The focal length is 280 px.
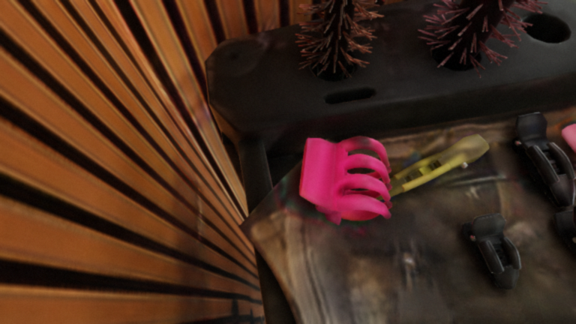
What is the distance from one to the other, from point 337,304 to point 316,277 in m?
0.01

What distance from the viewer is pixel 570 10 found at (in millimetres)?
184

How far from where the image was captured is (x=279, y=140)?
163 mm

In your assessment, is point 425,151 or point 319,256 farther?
point 425,151

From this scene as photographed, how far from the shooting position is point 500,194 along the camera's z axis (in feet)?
0.52

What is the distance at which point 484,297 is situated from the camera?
0.14 m

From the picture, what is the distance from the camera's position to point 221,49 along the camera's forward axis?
0.585ft

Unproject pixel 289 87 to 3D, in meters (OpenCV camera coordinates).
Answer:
(0.001, -0.043, 0.162)

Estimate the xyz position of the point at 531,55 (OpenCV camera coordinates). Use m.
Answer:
(0.144, -0.063, 0.167)

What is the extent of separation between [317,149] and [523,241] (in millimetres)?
119

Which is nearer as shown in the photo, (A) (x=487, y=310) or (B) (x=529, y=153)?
(A) (x=487, y=310)

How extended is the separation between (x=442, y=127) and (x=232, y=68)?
130 millimetres

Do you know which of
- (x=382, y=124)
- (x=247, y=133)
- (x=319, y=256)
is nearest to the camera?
(x=319, y=256)

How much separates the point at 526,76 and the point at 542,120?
0.03 meters

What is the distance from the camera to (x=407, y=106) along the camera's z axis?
0.16 meters

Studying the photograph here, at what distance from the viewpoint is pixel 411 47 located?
0.17m

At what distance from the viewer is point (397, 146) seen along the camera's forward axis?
166 millimetres
